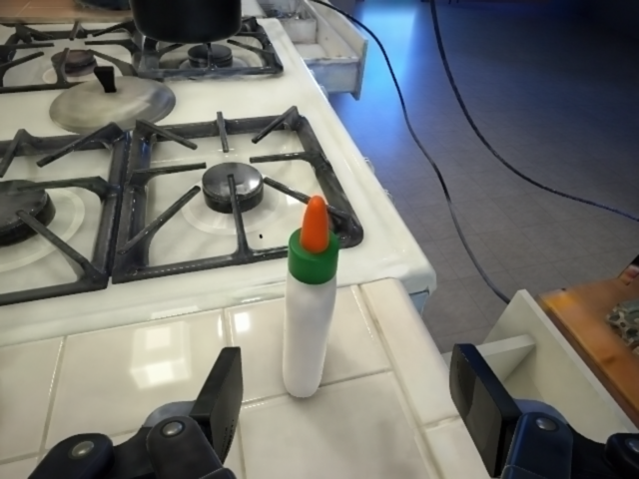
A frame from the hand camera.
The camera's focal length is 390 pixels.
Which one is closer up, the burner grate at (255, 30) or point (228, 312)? Point (228, 312).
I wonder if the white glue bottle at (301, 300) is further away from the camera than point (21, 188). No.
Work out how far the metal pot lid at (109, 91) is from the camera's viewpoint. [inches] Approx. 20.7 inches.
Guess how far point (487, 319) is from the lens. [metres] Approx. 1.445 metres.
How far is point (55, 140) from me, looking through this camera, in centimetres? Approx. 47.1 centimetres.
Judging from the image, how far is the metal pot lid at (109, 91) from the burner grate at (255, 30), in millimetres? Approx. 391 millimetres.
